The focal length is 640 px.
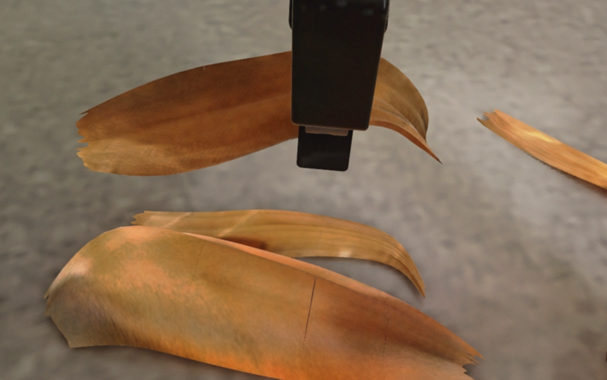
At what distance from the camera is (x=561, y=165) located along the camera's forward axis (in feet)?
1.598

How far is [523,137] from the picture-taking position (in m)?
0.512

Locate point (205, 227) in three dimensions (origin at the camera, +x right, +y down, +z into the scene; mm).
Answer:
(-67, 26, 437)

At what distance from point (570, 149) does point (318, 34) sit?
37.2 centimetres

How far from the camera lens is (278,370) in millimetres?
361

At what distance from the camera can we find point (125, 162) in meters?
0.300

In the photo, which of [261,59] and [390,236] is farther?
[390,236]

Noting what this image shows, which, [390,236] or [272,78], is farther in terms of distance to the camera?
[390,236]

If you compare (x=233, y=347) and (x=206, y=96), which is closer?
(x=206, y=96)

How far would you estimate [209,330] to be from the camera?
0.365 metres

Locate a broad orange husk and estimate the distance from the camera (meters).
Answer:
(252, 103), 0.311 meters

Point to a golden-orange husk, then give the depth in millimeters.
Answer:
(230, 297), 369 millimeters

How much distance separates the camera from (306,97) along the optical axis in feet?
0.687

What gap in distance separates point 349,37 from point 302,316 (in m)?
0.214

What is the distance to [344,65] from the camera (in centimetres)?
19.7

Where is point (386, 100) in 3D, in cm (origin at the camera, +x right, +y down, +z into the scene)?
(4.0, -4.3, 30.8)

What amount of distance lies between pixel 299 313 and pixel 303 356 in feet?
0.080

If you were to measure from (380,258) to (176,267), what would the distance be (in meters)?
0.134

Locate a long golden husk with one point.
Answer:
(513, 135)

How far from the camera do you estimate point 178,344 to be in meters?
0.365
